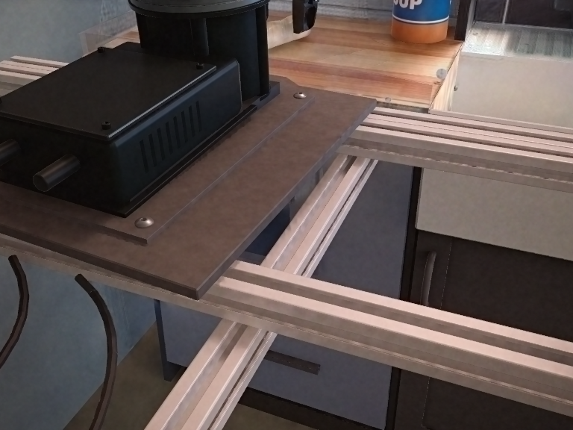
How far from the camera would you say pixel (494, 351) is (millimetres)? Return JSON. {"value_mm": 231}
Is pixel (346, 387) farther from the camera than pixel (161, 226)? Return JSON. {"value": true}
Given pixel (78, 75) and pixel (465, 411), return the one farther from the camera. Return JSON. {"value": "pixel (465, 411)"}
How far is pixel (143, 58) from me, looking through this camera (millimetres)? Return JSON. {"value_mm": 351}
